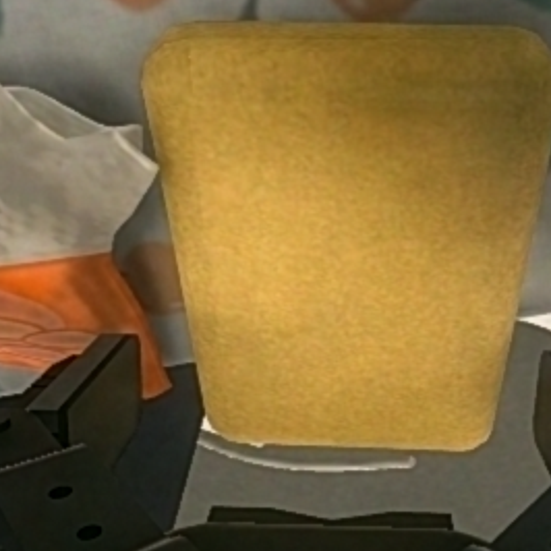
I'd like to know the width of the yellow sponge.
[a] 6.9 centimetres [b] 48.7 centimetres [c] 25.3 centimetres [d] 13.2 centimetres
[a] 6.9 centimetres
What's the camera depth reading for the yellow sponge?
[a] 8.9 centimetres [b] 18.9 centimetres [c] 13.0 centimetres [d] 6.1 centimetres
[c] 13.0 centimetres
